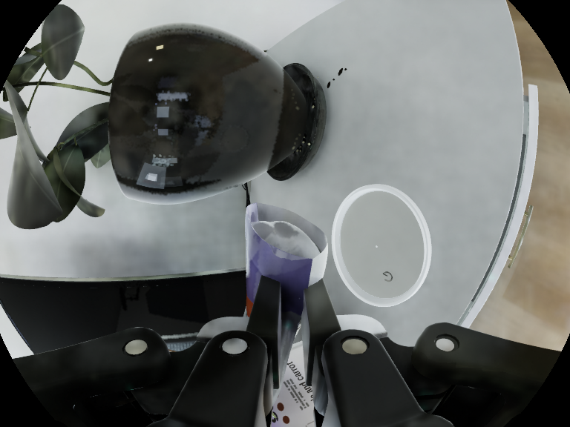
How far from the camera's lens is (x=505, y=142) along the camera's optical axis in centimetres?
7.8

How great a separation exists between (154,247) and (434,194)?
1.819 ft

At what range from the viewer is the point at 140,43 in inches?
4.44

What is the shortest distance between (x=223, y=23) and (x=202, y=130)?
453 mm

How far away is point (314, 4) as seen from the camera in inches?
16.94

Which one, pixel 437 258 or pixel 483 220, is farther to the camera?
pixel 437 258

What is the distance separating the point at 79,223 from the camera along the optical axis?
13.41 inches

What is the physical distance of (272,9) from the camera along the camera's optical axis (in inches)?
15.46

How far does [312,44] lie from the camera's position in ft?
0.78

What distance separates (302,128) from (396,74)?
0.14m

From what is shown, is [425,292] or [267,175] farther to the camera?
[267,175]

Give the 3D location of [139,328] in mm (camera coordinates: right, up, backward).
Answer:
(-31, -24, -33)

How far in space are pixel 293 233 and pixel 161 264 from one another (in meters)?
0.52

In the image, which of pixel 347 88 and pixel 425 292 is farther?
pixel 347 88

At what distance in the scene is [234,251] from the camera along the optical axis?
22.44 inches

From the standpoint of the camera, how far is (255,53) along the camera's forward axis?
0.18 m

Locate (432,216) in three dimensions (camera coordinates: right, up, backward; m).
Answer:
(0.113, -0.002, -0.137)
